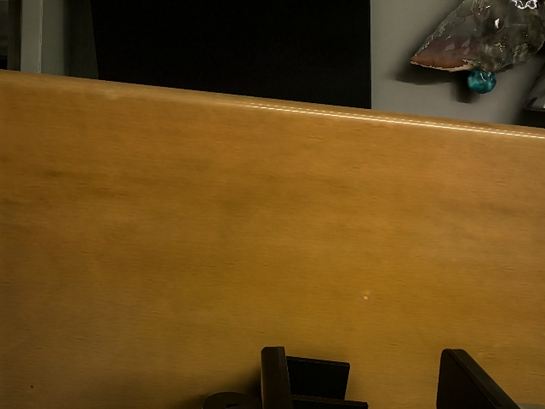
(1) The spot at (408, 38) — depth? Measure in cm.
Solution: The depth is 33.7 cm.
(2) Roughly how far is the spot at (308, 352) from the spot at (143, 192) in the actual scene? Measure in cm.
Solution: roughly 8.9 cm
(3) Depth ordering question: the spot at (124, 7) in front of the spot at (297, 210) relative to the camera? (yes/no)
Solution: No
